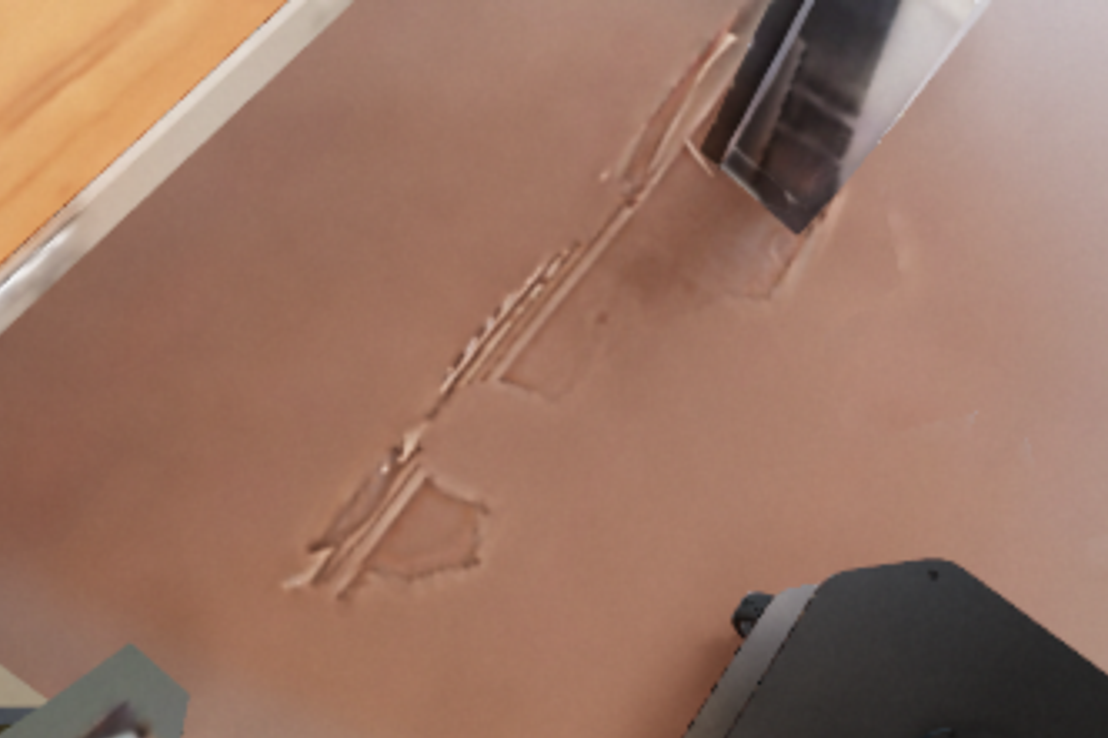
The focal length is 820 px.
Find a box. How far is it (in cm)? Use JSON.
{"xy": [805, 111], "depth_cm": 128.8}
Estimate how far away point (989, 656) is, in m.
0.899
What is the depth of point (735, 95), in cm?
135.2
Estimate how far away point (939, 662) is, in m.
0.889
